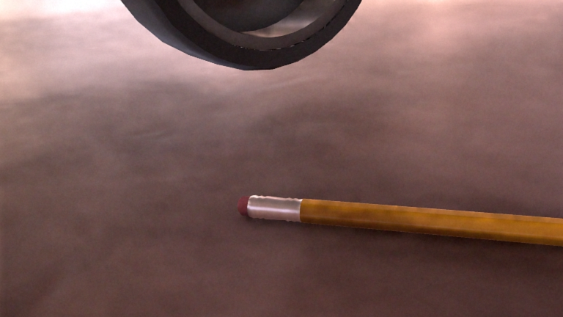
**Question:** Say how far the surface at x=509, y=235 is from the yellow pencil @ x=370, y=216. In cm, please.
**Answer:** 4.0 cm

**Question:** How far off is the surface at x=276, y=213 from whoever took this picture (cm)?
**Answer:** 17.0 cm

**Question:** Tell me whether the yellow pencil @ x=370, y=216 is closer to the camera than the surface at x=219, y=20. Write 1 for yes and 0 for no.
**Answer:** 1

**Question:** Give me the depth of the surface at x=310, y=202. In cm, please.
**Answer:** 16.8 cm

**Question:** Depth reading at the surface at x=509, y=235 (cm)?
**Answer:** 14.9 cm

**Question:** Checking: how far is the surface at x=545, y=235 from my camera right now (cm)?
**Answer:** 14.6 cm

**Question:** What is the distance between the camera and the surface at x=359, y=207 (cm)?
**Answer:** 16.3 cm

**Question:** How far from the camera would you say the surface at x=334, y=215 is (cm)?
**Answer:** 16.4 cm

